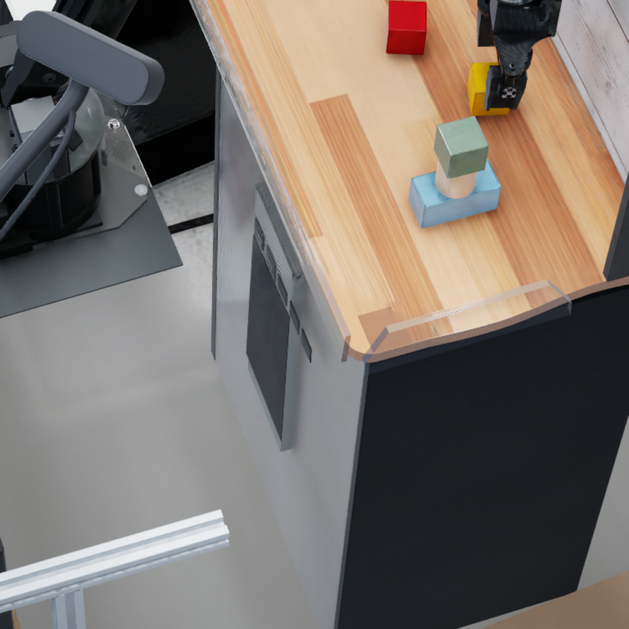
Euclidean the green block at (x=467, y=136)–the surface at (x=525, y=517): 0.45 m
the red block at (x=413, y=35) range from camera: 1.93 m
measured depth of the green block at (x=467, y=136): 1.81 m
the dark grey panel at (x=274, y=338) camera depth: 2.07 m
